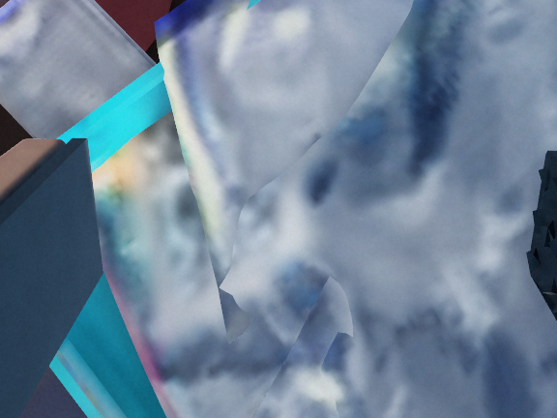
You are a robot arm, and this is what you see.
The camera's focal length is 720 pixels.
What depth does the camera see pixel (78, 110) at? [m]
0.19 m.
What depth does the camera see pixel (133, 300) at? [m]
0.15 m.
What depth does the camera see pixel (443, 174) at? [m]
0.13 m.
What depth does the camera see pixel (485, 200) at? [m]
0.13 m.
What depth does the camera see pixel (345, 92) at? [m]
0.14 m.
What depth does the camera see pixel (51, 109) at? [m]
0.19 m.
